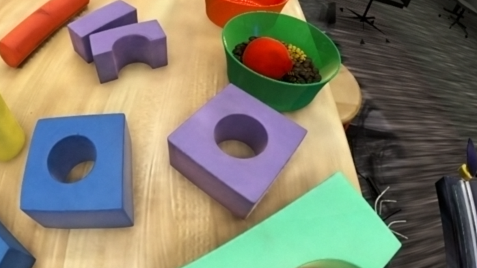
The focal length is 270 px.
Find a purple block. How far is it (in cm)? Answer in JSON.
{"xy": [196, 144], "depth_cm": 18.3}
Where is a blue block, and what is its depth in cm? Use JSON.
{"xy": [75, 140], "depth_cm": 17.1}
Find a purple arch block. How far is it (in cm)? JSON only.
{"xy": [116, 53], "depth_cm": 24.8}
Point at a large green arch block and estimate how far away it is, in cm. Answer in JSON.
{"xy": [347, 241], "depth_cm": 15.3}
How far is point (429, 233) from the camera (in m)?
1.21
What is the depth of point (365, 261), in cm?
14.4
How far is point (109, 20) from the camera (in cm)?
26.1
